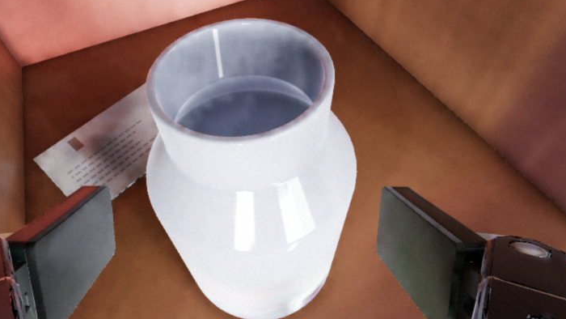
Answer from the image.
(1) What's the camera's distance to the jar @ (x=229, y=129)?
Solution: 7.5 inches
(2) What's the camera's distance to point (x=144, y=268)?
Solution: 8.6 inches
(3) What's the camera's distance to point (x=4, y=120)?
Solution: 10.3 inches
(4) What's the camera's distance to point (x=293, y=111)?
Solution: 7.0 inches
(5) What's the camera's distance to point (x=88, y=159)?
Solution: 10.6 inches
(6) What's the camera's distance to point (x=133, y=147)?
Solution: 10.9 inches
